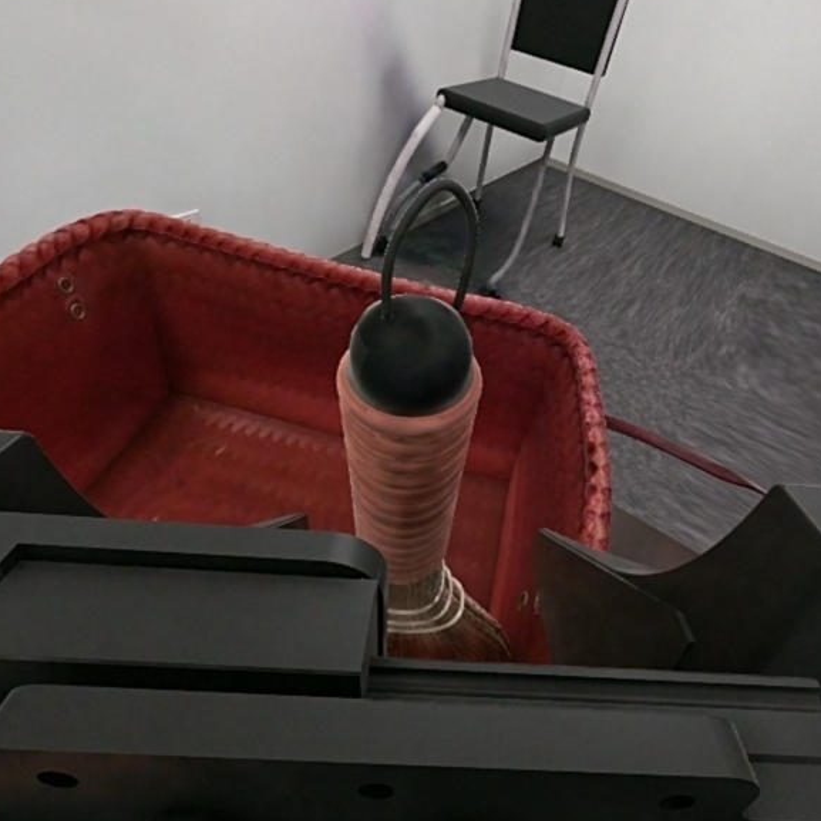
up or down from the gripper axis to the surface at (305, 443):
down
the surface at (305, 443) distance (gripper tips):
12.3 inches
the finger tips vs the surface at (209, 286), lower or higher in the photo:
lower
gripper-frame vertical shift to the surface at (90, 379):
2.6 inches down
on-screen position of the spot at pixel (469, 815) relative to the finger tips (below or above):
below
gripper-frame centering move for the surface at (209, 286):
7.2 inches to the left and 0.6 inches down
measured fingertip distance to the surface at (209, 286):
12.1 inches
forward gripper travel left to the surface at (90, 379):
7.6 inches
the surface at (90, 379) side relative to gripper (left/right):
left
